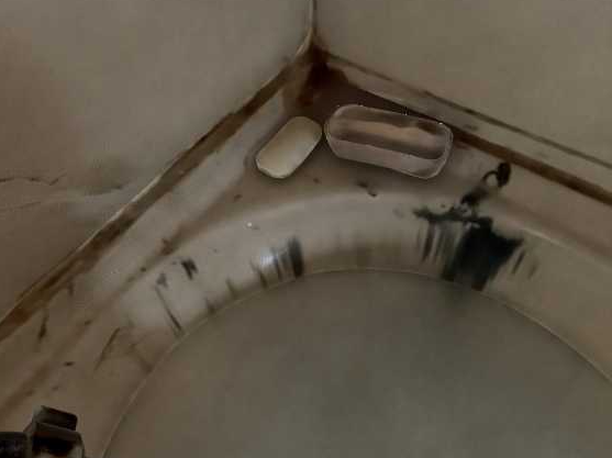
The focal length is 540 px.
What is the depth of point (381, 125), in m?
0.448
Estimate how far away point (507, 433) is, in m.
0.385
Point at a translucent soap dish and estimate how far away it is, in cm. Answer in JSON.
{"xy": [344, 136], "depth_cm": 46.5}
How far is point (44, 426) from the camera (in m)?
0.163
